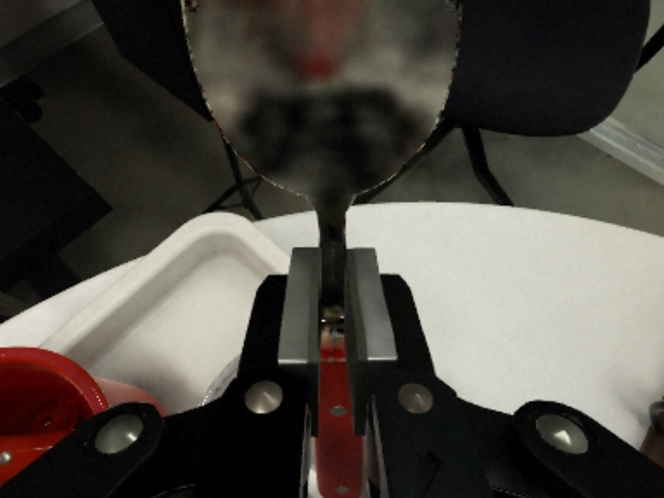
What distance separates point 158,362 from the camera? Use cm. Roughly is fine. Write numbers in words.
twenty-two centimetres
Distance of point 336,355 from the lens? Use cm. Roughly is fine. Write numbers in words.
ten centimetres
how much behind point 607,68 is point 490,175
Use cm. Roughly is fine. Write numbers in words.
thirty-four centimetres
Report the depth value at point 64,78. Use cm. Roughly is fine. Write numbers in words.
one hundred twenty-eight centimetres
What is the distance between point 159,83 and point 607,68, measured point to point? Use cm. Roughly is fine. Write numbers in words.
one hundred nineteen centimetres
